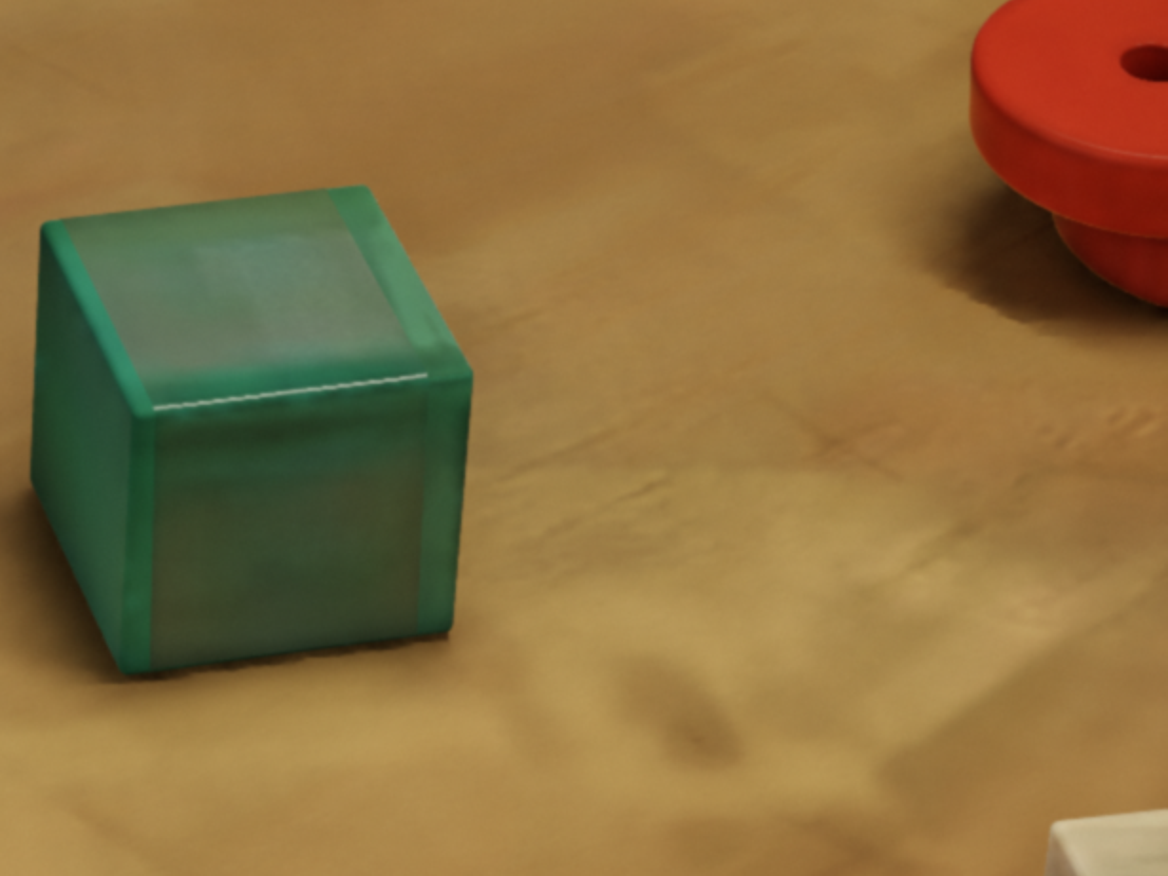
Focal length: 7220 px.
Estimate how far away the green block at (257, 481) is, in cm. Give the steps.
Actual size ~ 4.4 cm
Opposite edges: (225, 199), (278, 655)
Size in the image = sqrt((278 - 225)**2 + (655 - 199)**2) = 459 px
Depth = focal length * actual size / size in the image = 7220 * 4.4 / 459 = 69.2 cm
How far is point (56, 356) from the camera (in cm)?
67.4
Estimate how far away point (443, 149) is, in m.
0.745
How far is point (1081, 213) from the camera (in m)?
0.717
